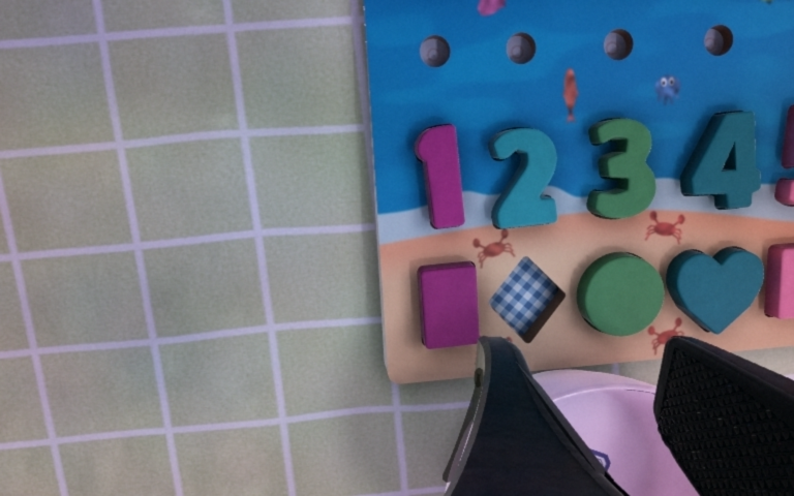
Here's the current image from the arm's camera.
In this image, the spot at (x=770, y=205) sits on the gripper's right.
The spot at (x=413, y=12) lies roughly 141 mm from the fingertips.
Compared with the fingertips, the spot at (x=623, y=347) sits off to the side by 56 mm right.
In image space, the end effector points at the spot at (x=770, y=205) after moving up.
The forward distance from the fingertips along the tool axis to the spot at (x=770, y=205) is 99 mm.
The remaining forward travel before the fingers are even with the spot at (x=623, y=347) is 87 mm.
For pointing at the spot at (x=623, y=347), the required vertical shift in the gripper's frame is down.
